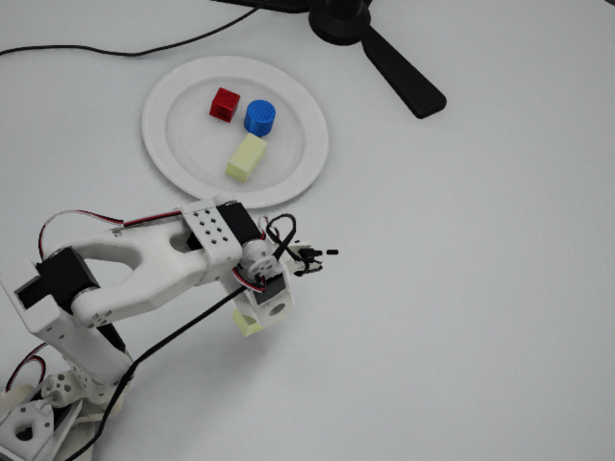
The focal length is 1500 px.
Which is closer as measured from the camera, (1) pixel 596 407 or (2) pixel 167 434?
(2) pixel 167 434

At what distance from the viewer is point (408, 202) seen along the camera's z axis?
1.359 meters

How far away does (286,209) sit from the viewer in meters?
1.328

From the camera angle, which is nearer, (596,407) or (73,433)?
(73,433)

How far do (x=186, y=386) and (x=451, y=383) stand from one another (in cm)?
22.5

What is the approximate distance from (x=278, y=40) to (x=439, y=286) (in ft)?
0.974

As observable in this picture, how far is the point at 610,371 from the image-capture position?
1.302 m

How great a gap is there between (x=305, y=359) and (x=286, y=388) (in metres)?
0.032

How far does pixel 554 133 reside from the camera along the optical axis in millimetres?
1439

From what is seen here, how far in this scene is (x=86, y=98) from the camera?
4.435 ft

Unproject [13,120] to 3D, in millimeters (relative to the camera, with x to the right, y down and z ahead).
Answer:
(-259, -97, 1323)

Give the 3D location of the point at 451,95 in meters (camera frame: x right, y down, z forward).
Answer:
(0.138, -0.130, 1.439)

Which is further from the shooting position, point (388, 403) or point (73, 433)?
point (388, 403)

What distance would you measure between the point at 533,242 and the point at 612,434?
0.195 metres

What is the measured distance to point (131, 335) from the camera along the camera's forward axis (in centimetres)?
122.9

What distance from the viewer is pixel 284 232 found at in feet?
4.312

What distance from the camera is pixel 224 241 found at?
102.9 centimetres
